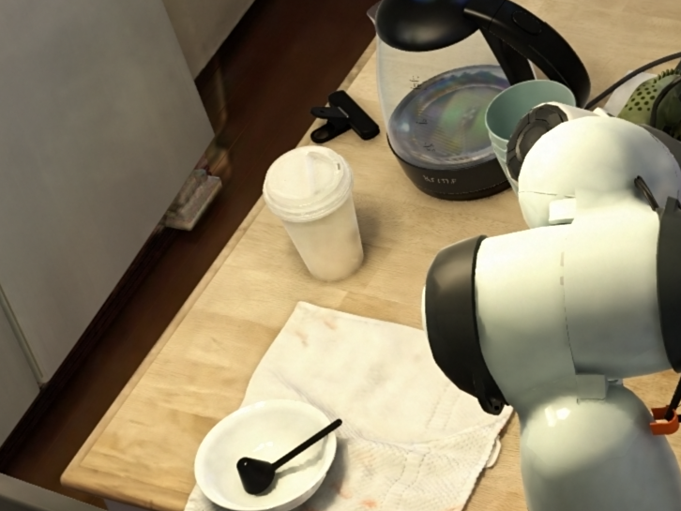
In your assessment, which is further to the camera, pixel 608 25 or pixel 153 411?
pixel 608 25

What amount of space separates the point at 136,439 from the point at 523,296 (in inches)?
42.32

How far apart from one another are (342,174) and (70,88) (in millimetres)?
1244

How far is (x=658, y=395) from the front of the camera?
10.281 feet

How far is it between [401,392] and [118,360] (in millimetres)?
1512

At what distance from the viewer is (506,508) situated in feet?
10.101

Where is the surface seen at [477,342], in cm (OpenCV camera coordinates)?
(9.3, 5.9, 226.3)

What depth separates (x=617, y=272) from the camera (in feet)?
7.339

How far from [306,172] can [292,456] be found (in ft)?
1.022

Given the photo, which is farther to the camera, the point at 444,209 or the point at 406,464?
the point at 444,209

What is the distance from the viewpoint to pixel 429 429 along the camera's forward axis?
3168mm

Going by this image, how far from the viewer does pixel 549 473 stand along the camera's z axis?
2.247 m

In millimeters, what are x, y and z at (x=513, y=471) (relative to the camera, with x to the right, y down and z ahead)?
(161, 201, 3110)

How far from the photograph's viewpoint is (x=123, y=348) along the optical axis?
4.698 m

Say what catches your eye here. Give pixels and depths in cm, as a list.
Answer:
- black clip (354,118): 351.0 cm
- black scoop (251,473): 314.3 cm
- white lid (327,184): 329.1 cm
- white lidded cup (328,252): 332.4 cm

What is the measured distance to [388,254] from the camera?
11.041 ft

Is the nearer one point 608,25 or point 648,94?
point 648,94

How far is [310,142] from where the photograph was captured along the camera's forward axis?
3523 millimetres
